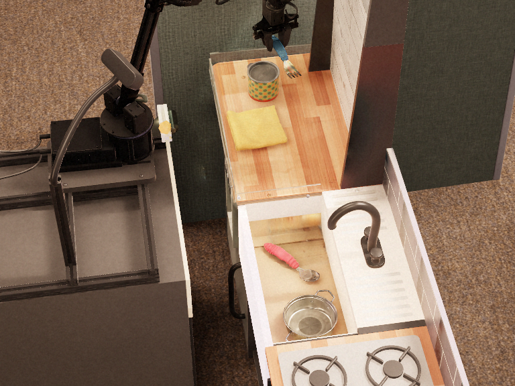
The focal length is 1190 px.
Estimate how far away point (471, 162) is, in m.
2.92
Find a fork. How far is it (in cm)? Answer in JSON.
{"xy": [277, 43], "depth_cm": 240.5}
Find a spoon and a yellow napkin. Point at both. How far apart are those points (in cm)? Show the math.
Spoon: pixel (310, 275), depth: about 224.0 cm
Yellow napkin: pixel (261, 121), depth: about 235.9 cm
Difference across the image: about 31.2 cm
Depth difference = 235.9 - 224.0 = 11.9 cm
Total distance = sqrt(difference across the image^2 + depth difference^2) = sqrt(31.2^2 + 11.9^2) = 33.4 cm
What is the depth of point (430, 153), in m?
2.88
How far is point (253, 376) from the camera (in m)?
2.60
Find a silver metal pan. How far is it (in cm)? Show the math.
Location: (322, 322)
Edge pixels: (283, 318), (337, 311)
Apparent span = sqrt((337 - 283)^2 + (318 - 311)^2) = 54 px
Physical span: about 9.9 cm
Distance = focal length * physical span / apparent span = 1190 * 9.9 / 54 = 218.2 cm
